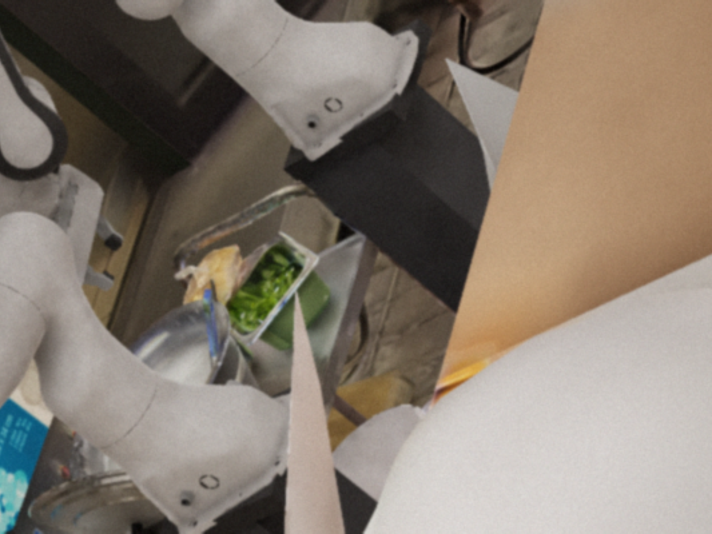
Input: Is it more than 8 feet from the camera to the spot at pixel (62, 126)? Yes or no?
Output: Yes
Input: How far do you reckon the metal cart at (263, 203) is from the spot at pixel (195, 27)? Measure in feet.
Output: 1.4
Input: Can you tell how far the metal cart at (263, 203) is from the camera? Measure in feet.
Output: 13.2
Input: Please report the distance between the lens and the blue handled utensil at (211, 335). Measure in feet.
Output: 12.2
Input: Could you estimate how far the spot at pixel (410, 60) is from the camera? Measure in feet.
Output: 12.1
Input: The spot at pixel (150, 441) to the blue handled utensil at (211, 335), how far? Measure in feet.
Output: 1.5
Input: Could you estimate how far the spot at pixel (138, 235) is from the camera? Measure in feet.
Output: 18.1
